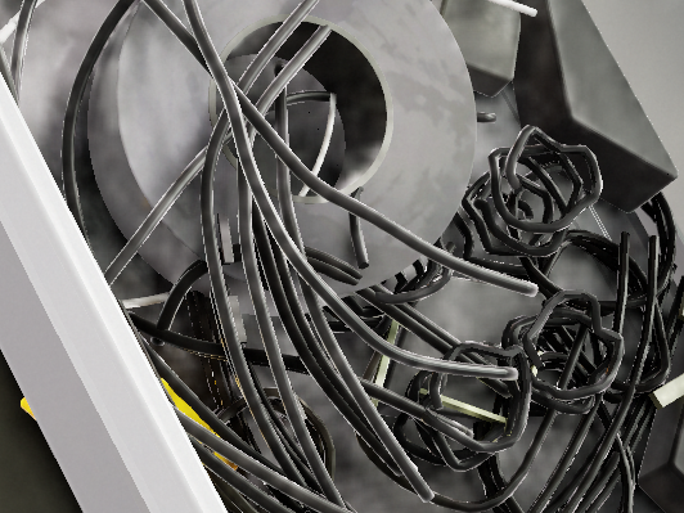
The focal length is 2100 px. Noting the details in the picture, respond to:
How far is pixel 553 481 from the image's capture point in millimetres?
881

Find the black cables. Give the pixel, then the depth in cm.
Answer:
(529,0), 97.6 cm

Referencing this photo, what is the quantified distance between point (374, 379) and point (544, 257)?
12.4 centimetres

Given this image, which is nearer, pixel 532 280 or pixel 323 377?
pixel 323 377

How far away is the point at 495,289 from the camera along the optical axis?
918 millimetres

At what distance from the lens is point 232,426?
32.91 inches

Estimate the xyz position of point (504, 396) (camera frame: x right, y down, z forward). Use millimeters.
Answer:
(68, 59, 886)

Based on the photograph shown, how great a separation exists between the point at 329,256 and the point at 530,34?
199 millimetres

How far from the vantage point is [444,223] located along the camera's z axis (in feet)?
2.801

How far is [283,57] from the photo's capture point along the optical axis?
35.18 inches

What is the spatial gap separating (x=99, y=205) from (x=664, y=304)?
10.61 inches

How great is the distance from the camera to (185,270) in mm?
818

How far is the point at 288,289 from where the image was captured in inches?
32.06

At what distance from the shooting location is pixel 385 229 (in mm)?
795

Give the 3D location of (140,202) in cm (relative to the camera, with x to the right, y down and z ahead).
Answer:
(-7.8, -2.1, 81.8)

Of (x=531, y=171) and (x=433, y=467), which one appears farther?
(x=531, y=171)

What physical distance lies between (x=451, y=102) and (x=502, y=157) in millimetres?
65

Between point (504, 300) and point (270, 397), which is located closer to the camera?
point (270, 397)
